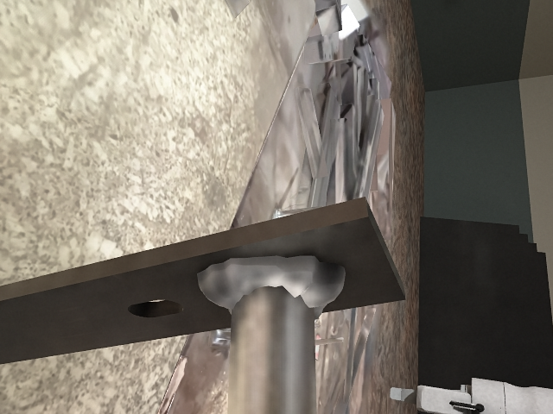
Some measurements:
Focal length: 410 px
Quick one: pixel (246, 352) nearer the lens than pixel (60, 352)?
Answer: yep
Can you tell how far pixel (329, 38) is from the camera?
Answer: 1.43 m
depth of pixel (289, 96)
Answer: 1.30 m
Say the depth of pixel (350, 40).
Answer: 1.69 m
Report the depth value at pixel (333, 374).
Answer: 1.58 m
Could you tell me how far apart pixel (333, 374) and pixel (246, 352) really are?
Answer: 1.63 m
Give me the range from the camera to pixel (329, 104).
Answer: 1.52 m
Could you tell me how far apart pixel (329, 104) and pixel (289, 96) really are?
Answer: 0.27 m
